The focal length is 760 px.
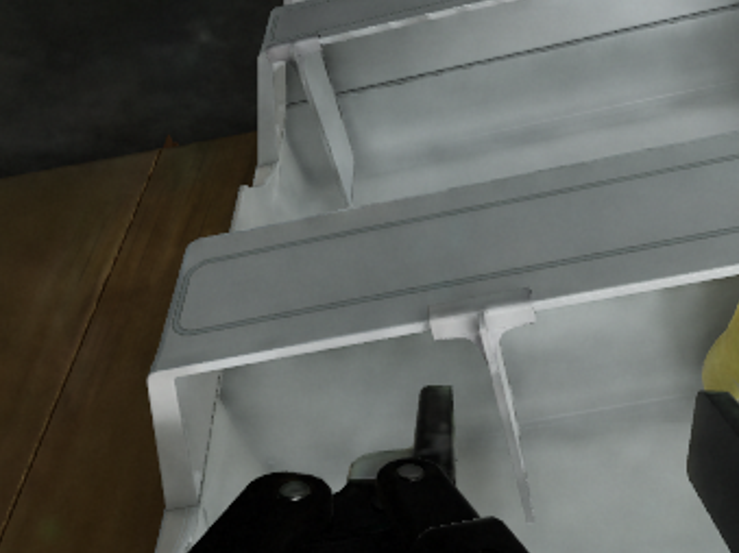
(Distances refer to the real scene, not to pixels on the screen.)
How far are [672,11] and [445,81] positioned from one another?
0.635 ft

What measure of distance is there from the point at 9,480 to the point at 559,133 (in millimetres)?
605

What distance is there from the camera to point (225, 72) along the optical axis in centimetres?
125.7

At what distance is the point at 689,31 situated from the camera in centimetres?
64.0

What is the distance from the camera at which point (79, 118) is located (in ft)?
4.31

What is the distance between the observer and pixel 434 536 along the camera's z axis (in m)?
0.10

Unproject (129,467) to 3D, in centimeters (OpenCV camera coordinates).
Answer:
(-22.0, 18.0, 71.4)

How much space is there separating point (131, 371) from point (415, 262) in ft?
1.90

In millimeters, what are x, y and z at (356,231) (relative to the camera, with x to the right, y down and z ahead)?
(-5, -19, 348)

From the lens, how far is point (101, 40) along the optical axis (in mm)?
1233

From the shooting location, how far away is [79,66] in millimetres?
1259

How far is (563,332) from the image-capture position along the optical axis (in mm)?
404

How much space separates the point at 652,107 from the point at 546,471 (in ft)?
1.29

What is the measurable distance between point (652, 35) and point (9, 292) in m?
0.80

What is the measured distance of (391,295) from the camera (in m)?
0.31

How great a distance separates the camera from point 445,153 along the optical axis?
709 mm

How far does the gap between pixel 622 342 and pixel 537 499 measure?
0.327 ft

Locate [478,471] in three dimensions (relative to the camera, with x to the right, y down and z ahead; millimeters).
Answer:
(65, 116, 436)
